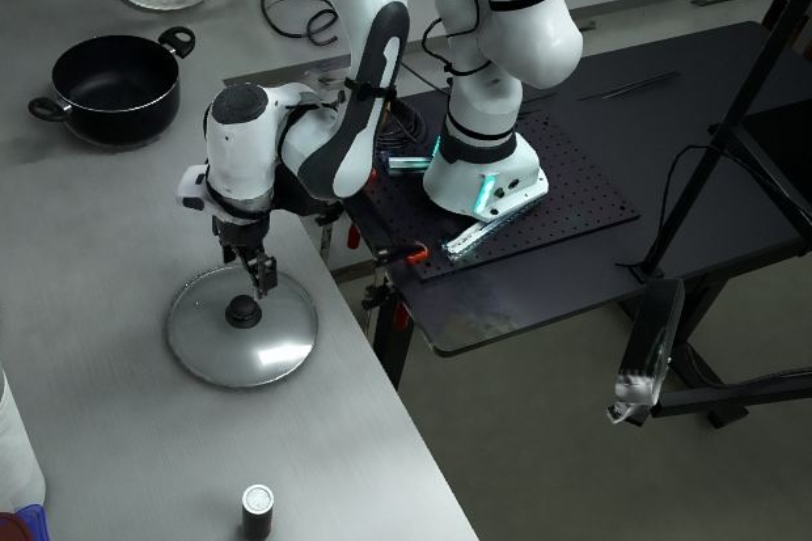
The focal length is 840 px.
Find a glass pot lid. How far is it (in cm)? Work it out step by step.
Pixel: (225, 334)
Endpoints: (167, 313), (315, 340)
Apparent size = √((315 − 167)² + (340 − 313)²) = 150 px
Real size ≈ 24.5 cm
Distance = focal length × real size ÷ apparent size = 840 × 24.5 ÷ 150 = 137.2 cm
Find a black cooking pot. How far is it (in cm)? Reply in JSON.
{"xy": [119, 70], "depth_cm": 175.2}
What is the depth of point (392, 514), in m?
1.176
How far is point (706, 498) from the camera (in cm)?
222.1
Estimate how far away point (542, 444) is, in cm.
229.6
